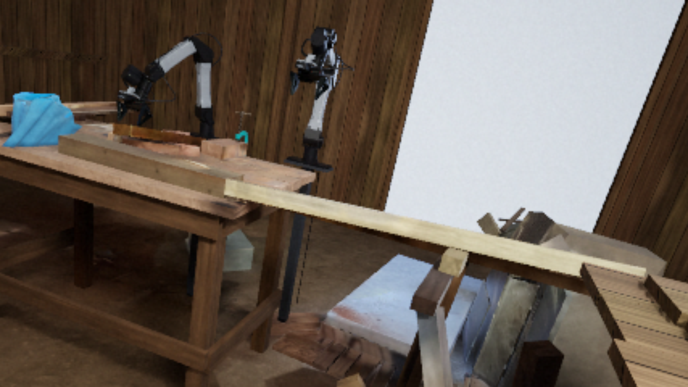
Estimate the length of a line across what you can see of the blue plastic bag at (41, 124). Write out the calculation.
Physical size ≈ 19.5 cm
Edges: (41, 93), (41, 146)
Size in pixels = 146 - 93 = 53 px
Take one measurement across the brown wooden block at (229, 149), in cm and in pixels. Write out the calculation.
Physical size ≈ 20.5 cm
Edges: (201, 149), (246, 149)
Size in pixels = 246 - 201 = 45 px
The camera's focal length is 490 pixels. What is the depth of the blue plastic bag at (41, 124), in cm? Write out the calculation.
Distance = focal length * physical size / size in pixels = 490 * 19.5 / 53 = 180.3 cm
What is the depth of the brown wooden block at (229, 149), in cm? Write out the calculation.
Distance = focal length * physical size / size in pixels = 490 * 20.5 / 45 = 223.2 cm
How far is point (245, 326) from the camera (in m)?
1.92
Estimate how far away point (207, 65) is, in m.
2.23
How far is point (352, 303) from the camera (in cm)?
259.7
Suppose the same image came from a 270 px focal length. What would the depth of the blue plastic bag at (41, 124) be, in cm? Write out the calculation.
Distance = focal length * physical size / size in pixels = 270 * 19.5 / 53 = 99.3 cm
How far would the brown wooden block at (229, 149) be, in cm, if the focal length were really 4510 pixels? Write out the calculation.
Distance = focal length * physical size / size in pixels = 4510 * 20.5 / 45 = 2054.6 cm
